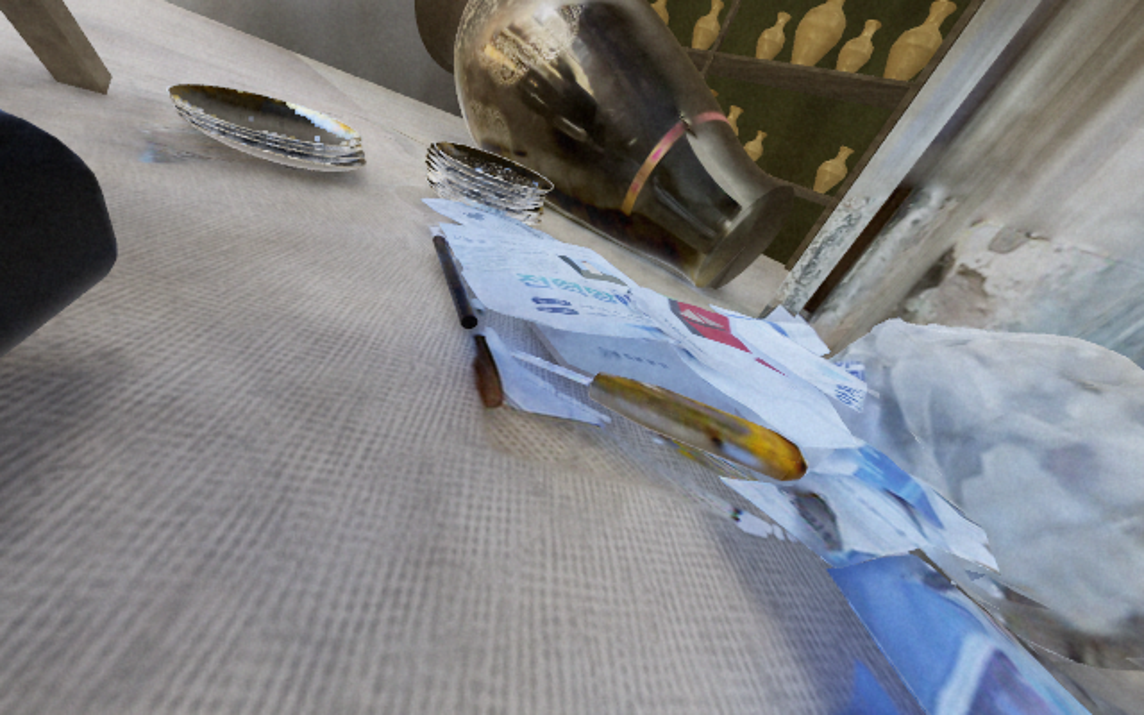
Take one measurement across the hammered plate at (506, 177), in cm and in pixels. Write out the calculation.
Actual size ≈ 20.6 cm
Opposite edges: (436, 148), (553, 187)
Size in pixels = √((553 − 436)² + (187 − 148)²) = 123 px
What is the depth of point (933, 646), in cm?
16.3
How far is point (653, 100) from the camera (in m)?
0.74
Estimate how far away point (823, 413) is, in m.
0.27
